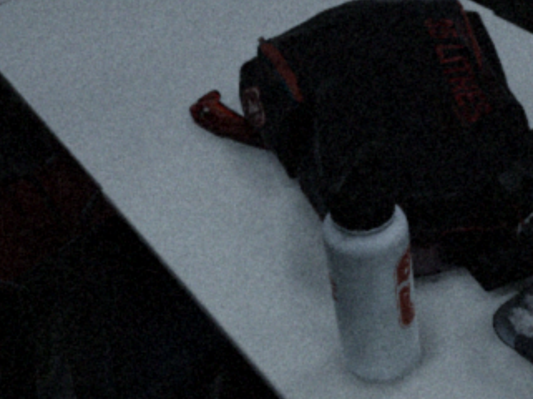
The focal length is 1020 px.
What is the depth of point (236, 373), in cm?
219.4
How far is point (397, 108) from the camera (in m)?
1.34
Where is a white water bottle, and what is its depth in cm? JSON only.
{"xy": [354, 256], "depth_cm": 104.5}
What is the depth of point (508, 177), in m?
1.13
